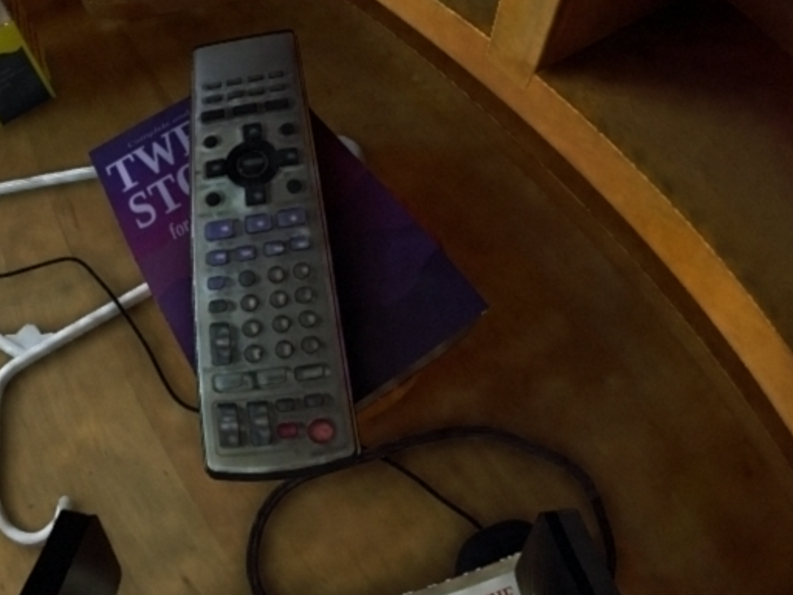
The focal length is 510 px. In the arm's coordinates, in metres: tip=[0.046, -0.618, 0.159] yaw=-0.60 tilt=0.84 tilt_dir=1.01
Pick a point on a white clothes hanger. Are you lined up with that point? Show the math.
White clothes hanger: pixel (28, 337)
Spot straight below the gripper: (332, 499)
Offset right in the picture ~ -0.178 m
Offset up in the picture ~ 0.079 m
Picture right, in the arm's axes = (cos(yaw), sin(yaw)) = (cos(-0.60), sin(-0.60)) = (0.825, -0.565)
Picture up, in the arm's axes = (-sin(yaw), cos(yaw)) = (0.565, 0.825)
Move = offset right * picture right + offset up * picture up = -0.178 * (0.825, -0.565) + 0.079 * (0.565, 0.825) = (-0.102, 0.166) m
Target = tip + move = (0.046, -0.618) + (-0.102, 0.166) = (-0.056, -0.452) m
Distance to move = sqrt((-0.102)**2 + 0.166**2) = 0.195 m
Lined up (within 0.02 m)? 0.195 >= 0.02, so no
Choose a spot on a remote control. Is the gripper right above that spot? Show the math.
Remote control: pixel (250, 82)
Spot straight below the gripper: (332, 499)
Offset right in the picture ~ -0.033 m
Offset up in the picture ~ 0.167 m
Picture right, in the arm's axes = (cos(yaw), sin(yaw)) = (cos(-0.60), sin(-0.60)) = (0.825, -0.565)
Picture up, in the arm's axes = (-sin(yaw), cos(yaw)) = (0.565, 0.825)
Move = offset right * picture right + offset up * picture up = -0.033 * (0.825, -0.565) + 0.167 * (0.565, 0.825) = (0.067, 0.156) m
Target = tip + move = (0.046, -0.618) + (0.067, 0.156) = (0.113, -0.462) m
Distance to move = sqrt(0.067**2 + 0.156**2) = 0.170 m
Lined up (within 0.02 m)? 0.170 >= 0.02, so no
